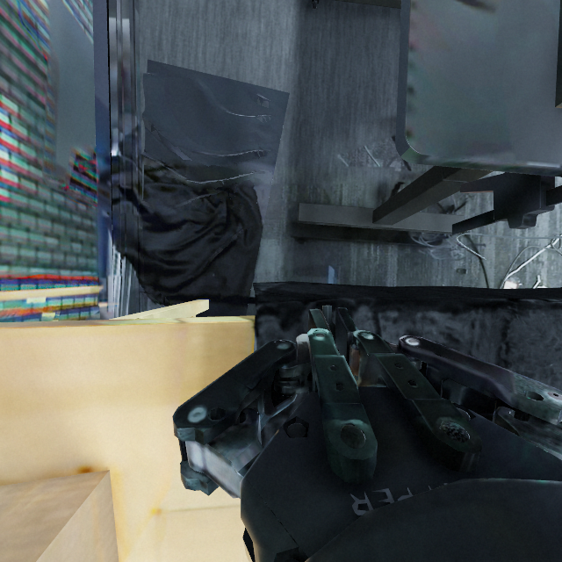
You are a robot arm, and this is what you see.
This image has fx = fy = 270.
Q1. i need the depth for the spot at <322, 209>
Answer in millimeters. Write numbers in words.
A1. Nine hundred eighty-seven millimetres.

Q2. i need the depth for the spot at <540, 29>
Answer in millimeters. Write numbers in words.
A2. Two hundred sixty-eight millimetres.

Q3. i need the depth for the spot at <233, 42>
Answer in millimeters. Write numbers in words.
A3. One thousand one hundred seven millimetres.

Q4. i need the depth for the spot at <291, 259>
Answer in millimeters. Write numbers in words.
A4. One thousand one hundred four millimetres.

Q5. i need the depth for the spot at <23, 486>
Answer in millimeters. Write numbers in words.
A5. One hundred eighty-two millimetres.

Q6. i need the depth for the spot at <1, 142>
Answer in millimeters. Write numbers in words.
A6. Five hundred seventy-one millimetres.

